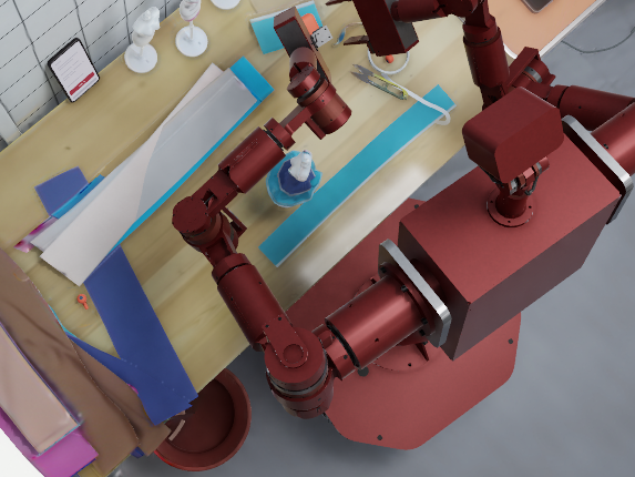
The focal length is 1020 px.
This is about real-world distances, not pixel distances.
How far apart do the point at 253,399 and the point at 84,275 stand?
0.876 metres

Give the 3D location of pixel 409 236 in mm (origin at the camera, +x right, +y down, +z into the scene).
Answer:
(135, -2, 1500)

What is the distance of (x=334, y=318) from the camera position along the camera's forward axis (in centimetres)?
149.9

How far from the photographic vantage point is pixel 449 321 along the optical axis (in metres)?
1.471

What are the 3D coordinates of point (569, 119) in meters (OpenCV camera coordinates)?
(0.387, -0.183, 1.567)

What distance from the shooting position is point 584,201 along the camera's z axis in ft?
4.896

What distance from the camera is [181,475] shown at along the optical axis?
263.9 centimetres

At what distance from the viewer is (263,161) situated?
5.368 feet

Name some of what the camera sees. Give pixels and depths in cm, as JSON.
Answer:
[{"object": "pale pink paper strip", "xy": [110, 221], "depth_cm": 195.8}, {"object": "dark blue paper strip", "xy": [157, 395], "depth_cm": 192.5}, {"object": "long dark blue strip", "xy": [146, 331], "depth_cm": 194.5}, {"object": "phone", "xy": [72, 69], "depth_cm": 190.6}]

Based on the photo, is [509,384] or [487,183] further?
[509,384]

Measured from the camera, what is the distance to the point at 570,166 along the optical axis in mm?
1515

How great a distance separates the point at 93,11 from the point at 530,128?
893 mm

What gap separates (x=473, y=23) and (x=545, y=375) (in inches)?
53.38

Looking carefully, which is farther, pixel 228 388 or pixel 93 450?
pixel 228 388

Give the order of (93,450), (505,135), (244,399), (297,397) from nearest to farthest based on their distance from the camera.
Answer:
(505,135) → (297,397) → (93,450) → (244,399)

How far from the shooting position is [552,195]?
1498 millimetres

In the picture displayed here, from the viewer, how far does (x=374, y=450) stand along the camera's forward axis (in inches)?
106.90

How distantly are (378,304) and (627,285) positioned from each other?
1.592 meters
